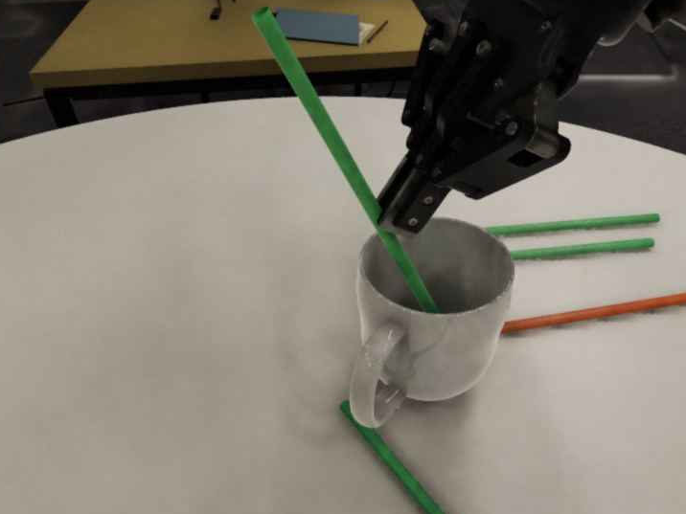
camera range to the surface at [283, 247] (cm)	50.9
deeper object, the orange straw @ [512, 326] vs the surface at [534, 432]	orange straw @ [512, 326]
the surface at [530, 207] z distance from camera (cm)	54.6
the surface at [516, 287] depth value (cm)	46.3
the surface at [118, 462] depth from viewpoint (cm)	35.4
